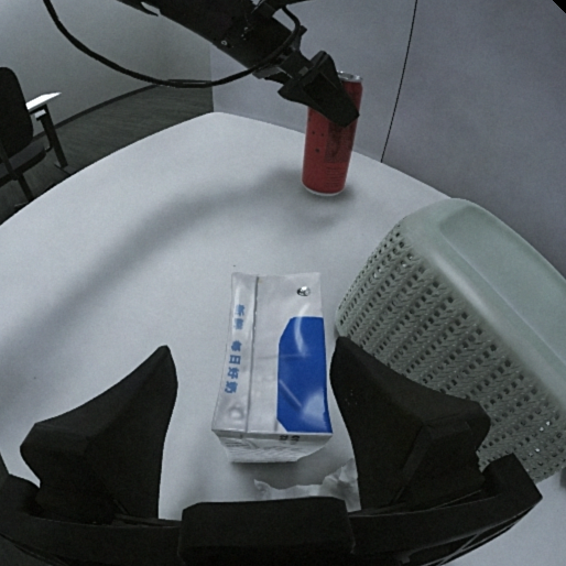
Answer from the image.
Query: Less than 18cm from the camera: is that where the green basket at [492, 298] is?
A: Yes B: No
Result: A
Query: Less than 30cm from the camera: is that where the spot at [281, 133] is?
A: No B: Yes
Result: A
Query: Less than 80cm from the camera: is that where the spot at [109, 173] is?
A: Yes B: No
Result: A
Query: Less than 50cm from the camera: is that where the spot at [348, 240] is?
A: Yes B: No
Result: A
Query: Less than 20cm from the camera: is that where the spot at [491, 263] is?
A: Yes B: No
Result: A
